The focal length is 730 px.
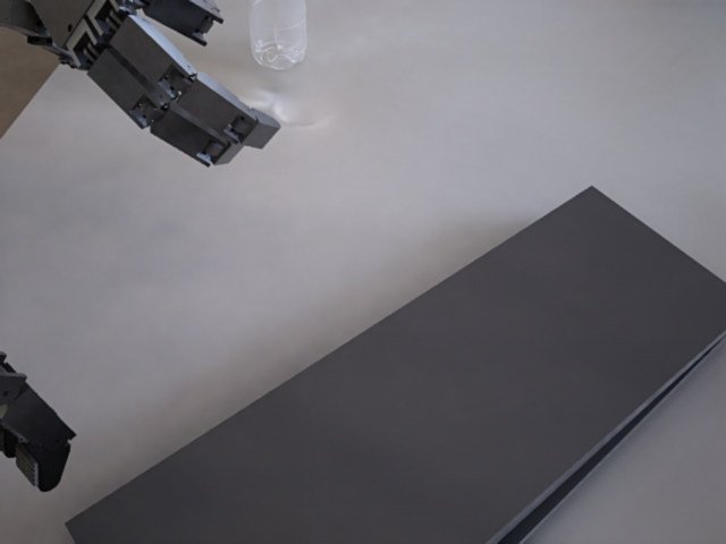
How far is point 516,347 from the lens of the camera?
0.533 meters

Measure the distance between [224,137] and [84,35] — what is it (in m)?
0.117

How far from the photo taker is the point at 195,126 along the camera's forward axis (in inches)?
20.76

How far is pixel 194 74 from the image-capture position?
1.655 feet

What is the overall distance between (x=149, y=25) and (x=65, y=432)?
282 millimetres

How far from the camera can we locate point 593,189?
25.42 inches

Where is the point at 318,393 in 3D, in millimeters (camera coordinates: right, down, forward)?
(-31, 84, 500)

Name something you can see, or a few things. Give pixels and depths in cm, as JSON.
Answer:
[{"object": "clear water bottle", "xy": [269, 26], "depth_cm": 76.9}]

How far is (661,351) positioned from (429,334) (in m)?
0.173

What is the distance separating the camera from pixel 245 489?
45.4 cm

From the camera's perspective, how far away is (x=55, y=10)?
523 mm

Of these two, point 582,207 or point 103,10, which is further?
point 582,207

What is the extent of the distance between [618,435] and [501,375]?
100 mm

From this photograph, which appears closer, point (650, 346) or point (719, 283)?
point (650, 346)

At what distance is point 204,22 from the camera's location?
0.528 meters

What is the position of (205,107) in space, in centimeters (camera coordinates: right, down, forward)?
(-11.1, -11.7, 51.4)

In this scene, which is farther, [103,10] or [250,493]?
[103,10]

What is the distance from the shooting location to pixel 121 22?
0.497 meters
